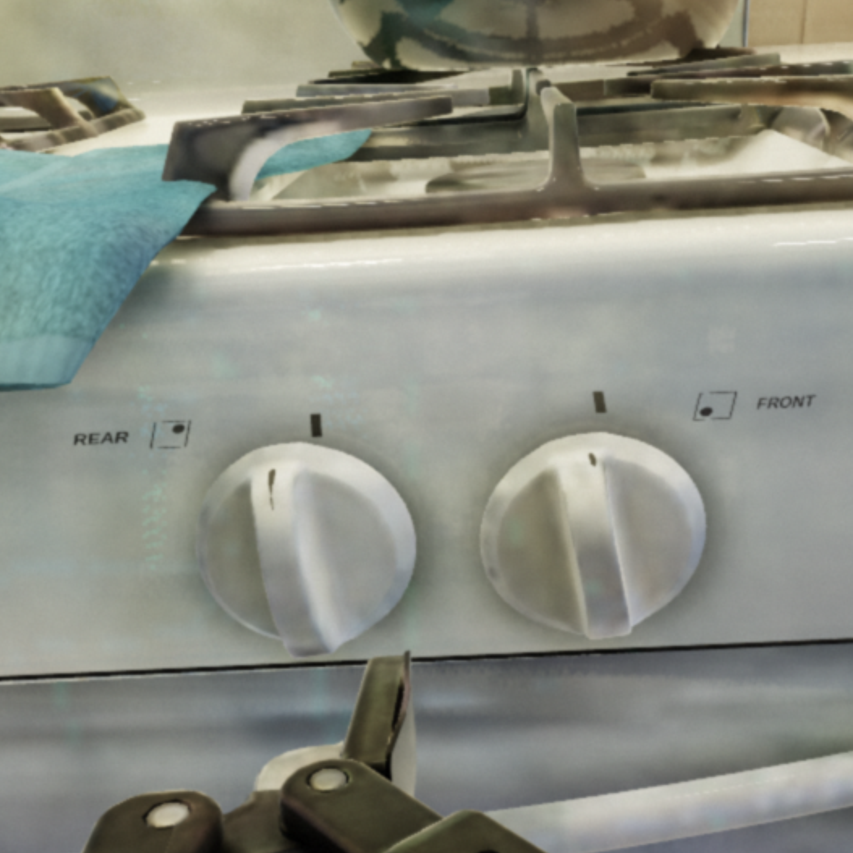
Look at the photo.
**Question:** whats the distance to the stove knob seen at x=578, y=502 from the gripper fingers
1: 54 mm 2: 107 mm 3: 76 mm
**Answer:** 1: 54 mm

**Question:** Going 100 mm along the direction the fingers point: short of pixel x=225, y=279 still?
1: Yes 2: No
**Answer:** 2: No

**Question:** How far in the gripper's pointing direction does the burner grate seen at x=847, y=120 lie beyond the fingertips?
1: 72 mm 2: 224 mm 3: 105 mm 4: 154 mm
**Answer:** 2: 224 mm

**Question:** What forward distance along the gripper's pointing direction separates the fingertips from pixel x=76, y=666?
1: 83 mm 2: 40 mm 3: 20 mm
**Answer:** 1: 83 mm

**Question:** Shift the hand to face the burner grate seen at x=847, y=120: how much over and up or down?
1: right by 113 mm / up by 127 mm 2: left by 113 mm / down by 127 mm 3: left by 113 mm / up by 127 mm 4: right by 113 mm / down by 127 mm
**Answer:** 1: right by 113 mm / up by 127 mm

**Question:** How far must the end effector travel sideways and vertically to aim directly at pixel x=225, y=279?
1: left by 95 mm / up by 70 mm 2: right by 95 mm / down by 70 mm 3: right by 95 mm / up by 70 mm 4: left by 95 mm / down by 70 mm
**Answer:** 1: left by 95 mm / up by 70 mm

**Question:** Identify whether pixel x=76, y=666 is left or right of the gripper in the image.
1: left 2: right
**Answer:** 1: left

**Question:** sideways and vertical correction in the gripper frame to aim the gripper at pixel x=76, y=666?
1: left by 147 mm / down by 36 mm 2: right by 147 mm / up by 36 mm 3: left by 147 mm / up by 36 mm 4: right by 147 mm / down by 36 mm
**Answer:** 1: left by 147 mm / down by 36 mm

